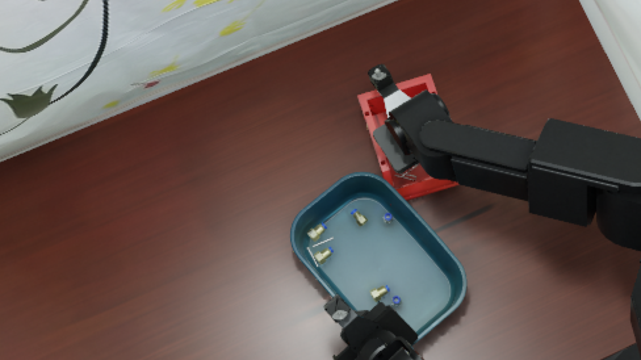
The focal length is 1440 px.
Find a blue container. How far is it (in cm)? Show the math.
Pixel: (409, 239)
Endpoints: (321, 194), (436, 325)
Apparent size = √((436 − 321)² + (325 − 194)²) = 174 px
Real size ≈ 24.5 cm
Depth = focal length × real size ÷ apparent size = 1440 × 24.5 ÷ 174 = 202.8 cm
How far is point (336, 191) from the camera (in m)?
2.022
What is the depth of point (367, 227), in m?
2.057
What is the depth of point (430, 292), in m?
2.029
